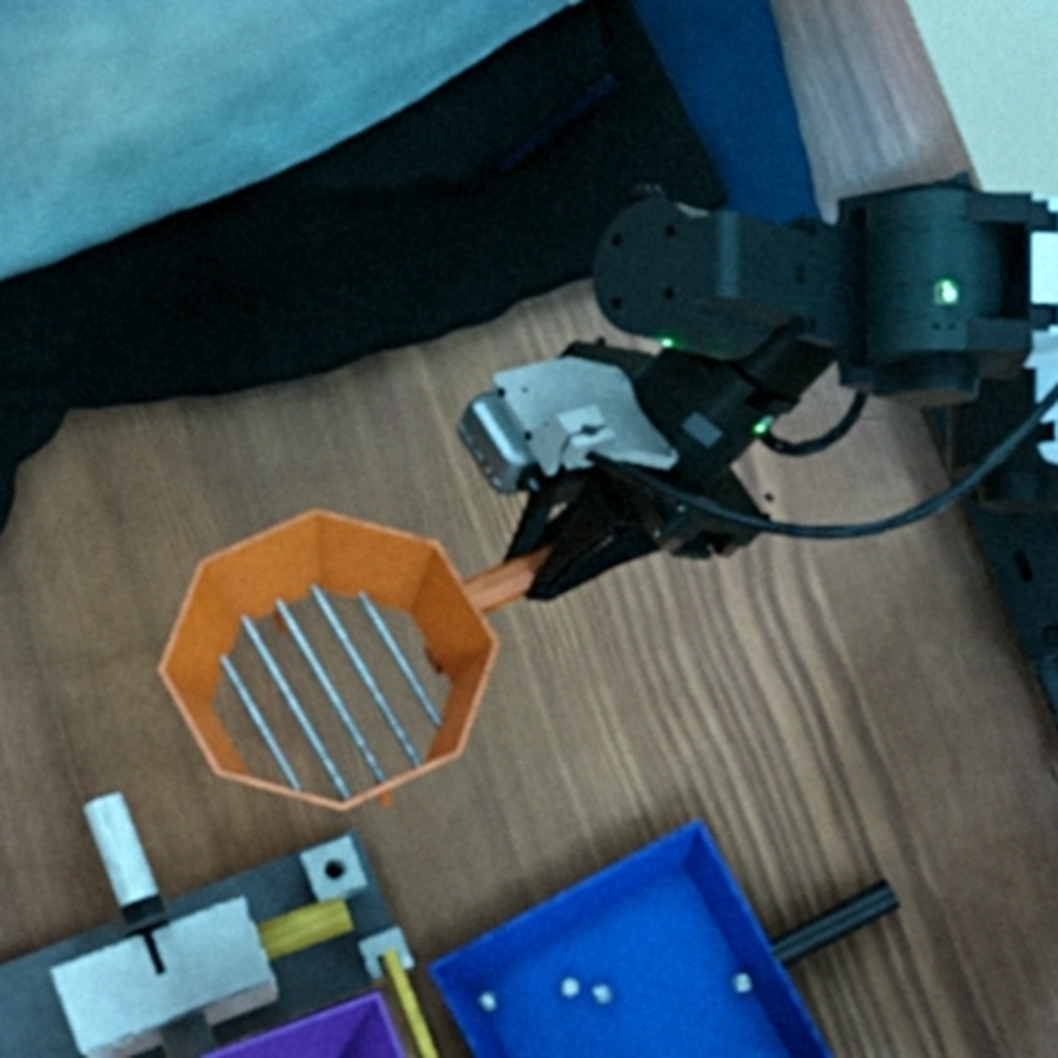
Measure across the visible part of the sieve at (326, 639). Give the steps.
Physical size ≈ 13.7 cm
Edge pixels: (186, 599), (484, 684)
Size in pixels = √((484 - 186)² + (684 - 599)²) = 310 px
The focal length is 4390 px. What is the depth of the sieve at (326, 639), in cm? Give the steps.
Depth = focal length · physical size / size in pixels = 4390 · 13.7 / 310 = 194.0 cm
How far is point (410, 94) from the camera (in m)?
2.161
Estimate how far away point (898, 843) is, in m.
2.141
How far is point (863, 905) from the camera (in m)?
2.110
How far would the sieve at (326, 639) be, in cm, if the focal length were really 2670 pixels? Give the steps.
Depth = focal length · physical size / size in pixels = 2670 · 13.7 / 310 = 118.0 cm
